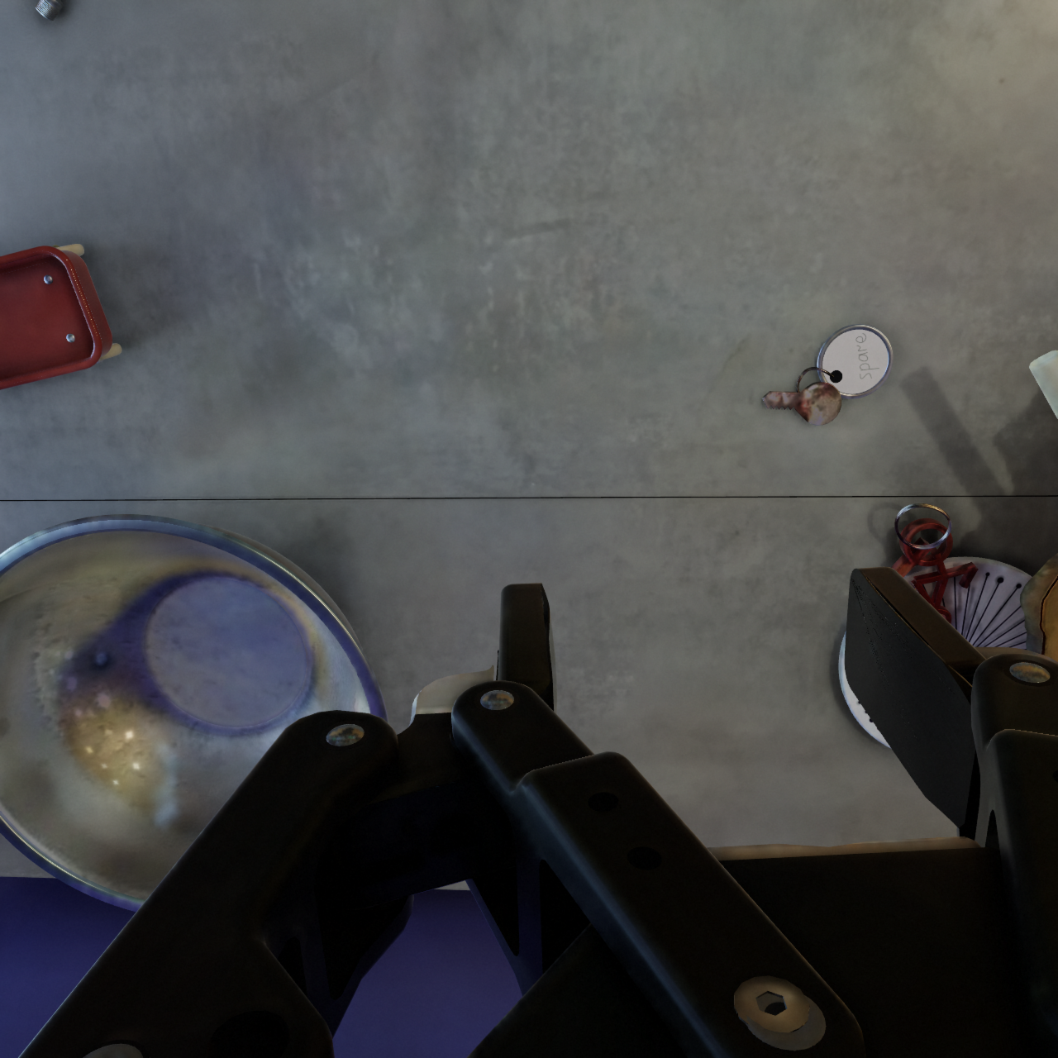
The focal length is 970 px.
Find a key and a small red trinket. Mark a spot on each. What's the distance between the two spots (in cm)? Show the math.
Key: pixel (870, 360), depth ≈ 41.4 cm
Small red trinket: pixel (910, 557), depth ≈ 43.1 cm
Gap in the image plane ≈ 8.7 cm
Depth gap = 43.1 − 41.4 = 1.7 cm
Straight-line distance = √(gap in the image plane² + depth gap²) = √(8.7² + 1.7²) = 8.9 cm
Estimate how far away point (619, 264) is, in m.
0.41
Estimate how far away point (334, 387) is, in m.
0.44
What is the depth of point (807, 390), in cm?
41.9
